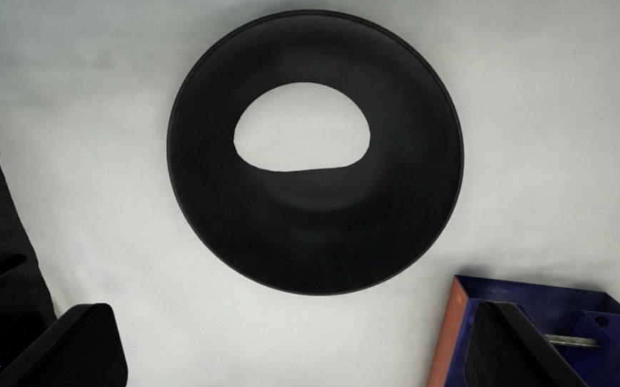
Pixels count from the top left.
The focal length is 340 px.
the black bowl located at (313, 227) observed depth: 264 mm
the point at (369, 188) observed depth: 255 mm
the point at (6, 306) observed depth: 1494 mm
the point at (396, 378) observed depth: 316 mm
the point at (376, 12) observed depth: 220 mm
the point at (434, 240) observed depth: 201 mm
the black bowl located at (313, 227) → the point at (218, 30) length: 154 mm
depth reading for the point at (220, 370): 317 mm
